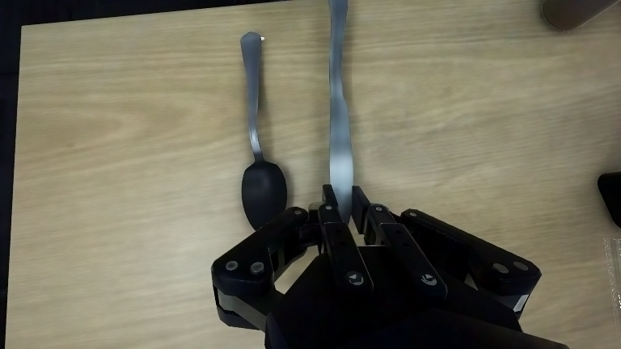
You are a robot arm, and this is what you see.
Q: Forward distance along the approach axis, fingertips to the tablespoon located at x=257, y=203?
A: 0.6 in.
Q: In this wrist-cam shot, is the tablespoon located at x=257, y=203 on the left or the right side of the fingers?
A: Left.
